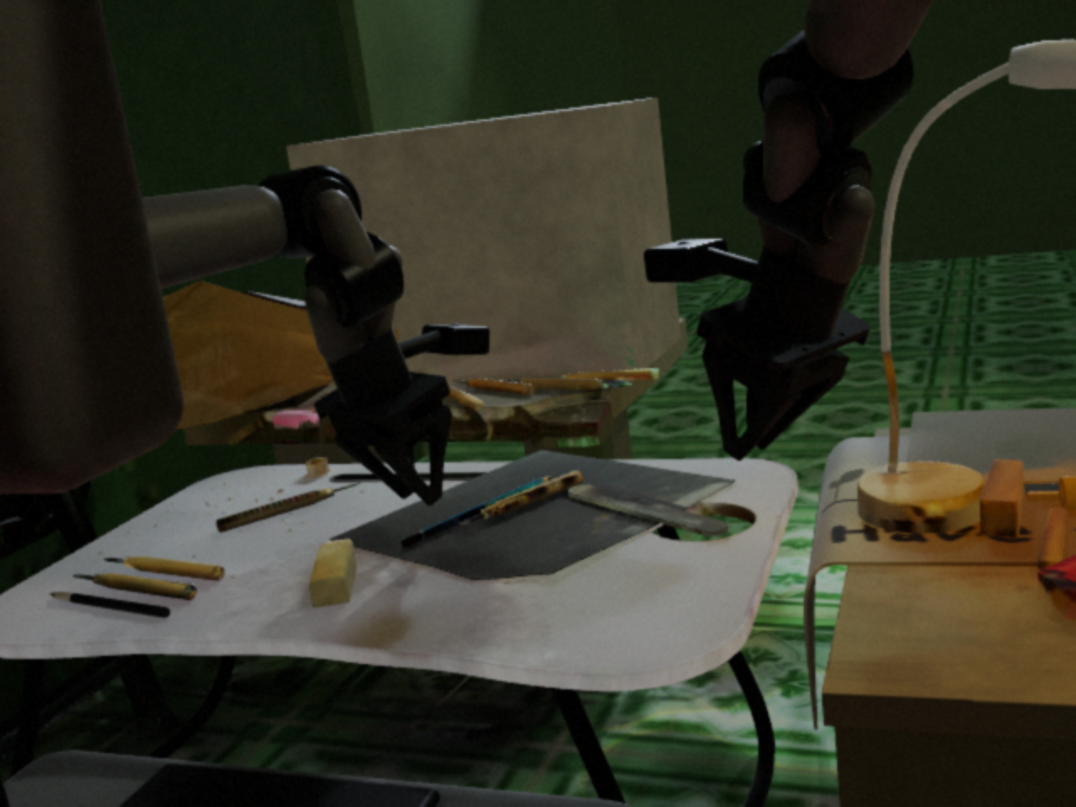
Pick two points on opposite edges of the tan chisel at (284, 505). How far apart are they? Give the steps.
Real size ≈ 14.1 cm
Edge pixels: (216, 526), (359, 483)
Apparent size = √((359 - 216)² + (526 - 483)²) = 149 px
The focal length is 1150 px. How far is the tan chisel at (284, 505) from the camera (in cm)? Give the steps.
Distance = focal length · real size / apparent size = 1150 · 14.1 / 149 = 108.8 cm
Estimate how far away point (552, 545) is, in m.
0.899
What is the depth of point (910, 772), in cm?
68.4
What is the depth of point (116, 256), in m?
0.464
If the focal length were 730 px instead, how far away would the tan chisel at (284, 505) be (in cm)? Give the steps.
Distance = focal length · real size / apparent size = 730 · 14.1 / 149 = 69.1 cm
